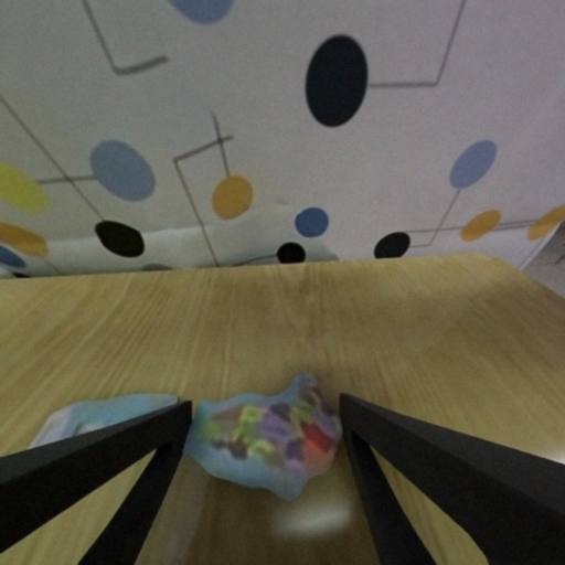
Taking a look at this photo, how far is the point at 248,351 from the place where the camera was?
0.138 metres

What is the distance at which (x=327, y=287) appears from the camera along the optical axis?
0.185m

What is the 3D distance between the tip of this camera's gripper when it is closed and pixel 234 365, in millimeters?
54

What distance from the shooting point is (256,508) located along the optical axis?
0.084 meters

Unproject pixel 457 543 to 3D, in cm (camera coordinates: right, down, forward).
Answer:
(7.1, 10.6, 7.6)

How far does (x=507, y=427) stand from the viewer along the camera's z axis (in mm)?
103

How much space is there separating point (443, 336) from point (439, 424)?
65 mm

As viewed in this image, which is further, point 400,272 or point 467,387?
point 400,272

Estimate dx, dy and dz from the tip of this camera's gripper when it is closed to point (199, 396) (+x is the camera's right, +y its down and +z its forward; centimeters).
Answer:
(-4.5, 1.4, 3.4)

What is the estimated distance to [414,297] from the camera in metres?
0.173

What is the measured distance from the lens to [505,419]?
0.105 meters

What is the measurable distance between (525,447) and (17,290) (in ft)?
1.357

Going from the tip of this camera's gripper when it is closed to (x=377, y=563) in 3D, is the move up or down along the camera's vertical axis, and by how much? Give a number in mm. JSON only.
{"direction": "down", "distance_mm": 52}

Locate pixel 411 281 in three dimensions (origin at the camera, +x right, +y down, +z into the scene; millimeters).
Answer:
(129, -1, 189)

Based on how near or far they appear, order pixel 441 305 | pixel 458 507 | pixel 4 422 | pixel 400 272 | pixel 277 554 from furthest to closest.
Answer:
pixel 400 272 > pixel 441 305 > pixel 4 422 > pixel 277 554 > pixel 458 507

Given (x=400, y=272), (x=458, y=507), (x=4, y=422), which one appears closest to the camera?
(x=458, y=507)

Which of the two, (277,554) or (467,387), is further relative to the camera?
(467,387)

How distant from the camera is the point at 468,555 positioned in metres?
0.074

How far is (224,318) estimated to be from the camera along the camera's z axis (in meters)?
0.160

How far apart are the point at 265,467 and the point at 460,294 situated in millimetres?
211

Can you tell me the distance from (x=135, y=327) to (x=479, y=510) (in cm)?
19.8

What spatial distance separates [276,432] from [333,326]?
0.090 m

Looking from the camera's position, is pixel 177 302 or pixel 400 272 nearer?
pixel 177 302

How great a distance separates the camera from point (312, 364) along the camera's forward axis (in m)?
0.130

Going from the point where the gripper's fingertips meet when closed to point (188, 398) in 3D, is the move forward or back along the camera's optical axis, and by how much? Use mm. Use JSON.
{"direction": "forward", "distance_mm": 33}

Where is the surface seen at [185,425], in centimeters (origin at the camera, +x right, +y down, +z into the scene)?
(-4.0, 5.9, 7.7)

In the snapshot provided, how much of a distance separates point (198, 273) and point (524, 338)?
0.287m
